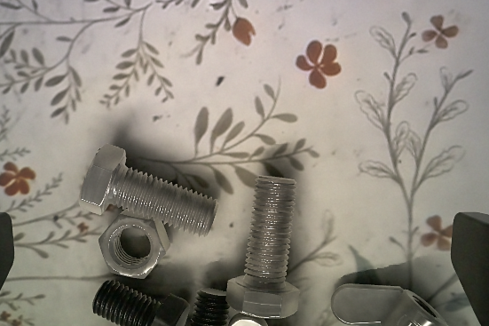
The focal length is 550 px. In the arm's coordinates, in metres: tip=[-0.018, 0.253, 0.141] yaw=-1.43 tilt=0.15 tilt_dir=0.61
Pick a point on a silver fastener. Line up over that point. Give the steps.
Silver fastener: pixel (363, 304)
Where the gripper would land: (252, 168)
Gap right in the picture ≈ 0.042 m
Gap up in the picture ≈ -0.050 m
Picture right, in the arm's axes = (cos(yaw), sin(yaw)) = (cos(-1.43), sin(-1.43)) = (0.140, -0.990)
Picture up, in the arm's axes = (-sin(yaw), cos(yaw)) = (0.990, 0.140)
Move = gap right × picture right + gap up × picture up = 0.042 × (0.140, -0.990) + (-0.050) × (0.990, 0.140) = (-0.044, -0.049) m
Goal = tip + move = (-0.018, 0.253) + (-0.044, -0.049) = (-0.062, 0.204) m
Length of the move = √((-0.044)² + (-0.049)²) = 0.066 m
Lined up to begin with (within 0.02 m)? 0.066 ≥ 0.02, so no
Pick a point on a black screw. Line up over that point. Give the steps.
Black screw: pixel (143, 310)
Where the gripper would land: (252, 168)
Gap right in the picture ≈ -0.040 m
Gap up in the picture ≈ -0.052 m
Picture right, in the arm's axes = (cos(yaw), sin(yaw)) = (cos(-1.43), sin(-1.43)) = (0.140, -0.990)
Picture up, in the arm's axes = (-sin(yaw), cos(yaw)) = (0.990, 0.140)
Move = gap right × picture right + gap up × picture up = -0.040 × (0.140, -0.990) + (-0.052) × (0.990, 0.140) = (-0.057, 0.032) m
Goal = tip + move = (-0.018, 0.253) + (-0.057, 0.032) = (-0.075, 0.285) m
Length of the move = √((-0.057)² + 0.032²) = 0.065 m
Lined up to begin with (within 0.02 m)? 0.065 ≥ 0.02, so no
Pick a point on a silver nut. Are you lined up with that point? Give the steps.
Silver nut: pixel (158, 242)
Where the gripper would land: (252, 168)
Gap right in the picture ≈ -0.034 m
Gap up in the picture ≈ -0.026 m
Picture right, in the arm's axes = (cos(yaw), sin(yaw)) = (cos(-1.43), sin(-1.43)) = (0.140, -0.990)
Picture up, in the arm's axes = (-sin(yaw), cos(yaw)) = (0.990, 0.140)
Move = gap right × picture right + gap up × picture up = -0.034 × (0.140, -0.990) + (-0.026) × (0.990, 0.140) = (-0.030, 0.030) m
Goal = tip + move = (-0.018, 0.253) + (-0.030, 0.030) = (-0.048, 0.283) m
Length of the move = √((-0.030)² + 0.030²) = 0.042 m
Lined up (within 0.02 m)? 0.042 ≥ 0.02, so no
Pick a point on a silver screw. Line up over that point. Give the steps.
Silver screw: pixel (269, 238)
Where the gripper would land: (252, 168)
Gap right in the picture ≈ 0.007 m
Gap up in the picture ≈ -0.023 m
Picture right, in the arm's axes = (cos(yaw), sin(yaw)) = (cos(-1.43), sin(-1.43)) = (0.140, -0.990)
Picture up, in the arm's axes = (-sin(yaw), cos(yaw)) = (0.990, 0.140)
Move = gap right × picture right + gap up × picture up = 0.007 × (0.140, -0.990) + (-0.023) × (0.990, 0.140) = (-0.022, -0.010) m
Goal = tip + move = (-0.018, 0.253) + (-0.022, -0.010) = (-0.040, 0.243) m
Length of the move = √((-0.022)² + (-0.010)²) = 0.024 m
Lined up to begin with (within 0.02 m)? 0.024 ≥ 0.02, so no
